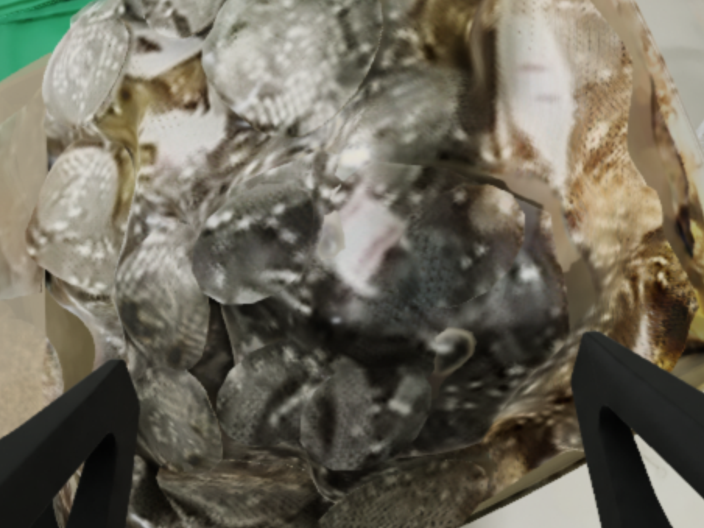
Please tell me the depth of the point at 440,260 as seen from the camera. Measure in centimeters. 11 centimeters or so.
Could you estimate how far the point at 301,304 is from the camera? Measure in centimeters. Around 11 centimeters.
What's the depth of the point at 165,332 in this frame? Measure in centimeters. Estimated at 13 centimeters.
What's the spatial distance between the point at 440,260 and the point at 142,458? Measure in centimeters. Approximately 10 centimeters.
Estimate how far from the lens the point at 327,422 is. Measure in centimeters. I'd say 11 centimeters.
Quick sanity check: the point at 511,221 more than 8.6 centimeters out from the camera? yep
